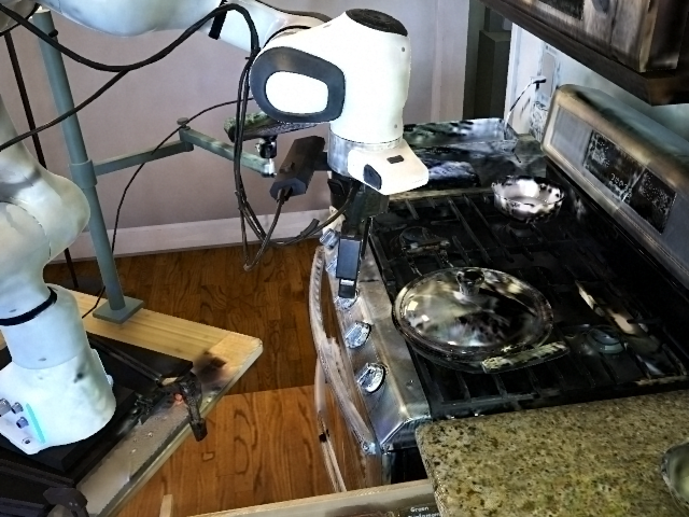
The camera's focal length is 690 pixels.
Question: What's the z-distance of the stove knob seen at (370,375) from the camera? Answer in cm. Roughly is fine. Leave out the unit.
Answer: 118

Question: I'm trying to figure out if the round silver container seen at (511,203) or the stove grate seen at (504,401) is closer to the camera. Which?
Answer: stove grate

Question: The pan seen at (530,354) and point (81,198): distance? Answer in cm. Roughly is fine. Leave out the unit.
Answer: 70

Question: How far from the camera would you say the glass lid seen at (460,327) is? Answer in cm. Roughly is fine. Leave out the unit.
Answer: 111

